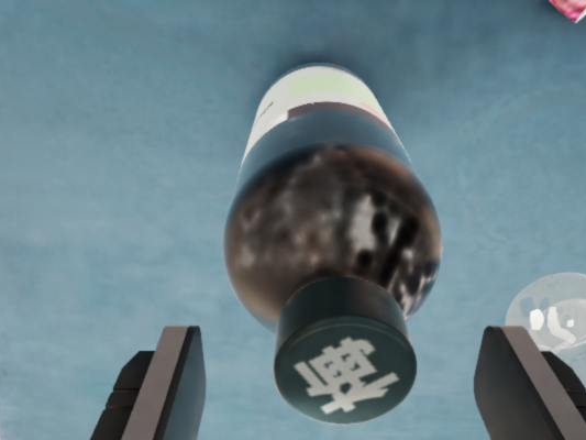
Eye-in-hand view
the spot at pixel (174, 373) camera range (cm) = 9.2
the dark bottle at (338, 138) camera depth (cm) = 14.0
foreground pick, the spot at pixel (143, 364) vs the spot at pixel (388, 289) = spot at pixel (143, 364)
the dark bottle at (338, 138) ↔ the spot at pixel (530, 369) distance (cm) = 7.6
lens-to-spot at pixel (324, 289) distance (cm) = 10.6
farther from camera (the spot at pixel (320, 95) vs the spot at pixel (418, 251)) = spot at pixel (320, 95)
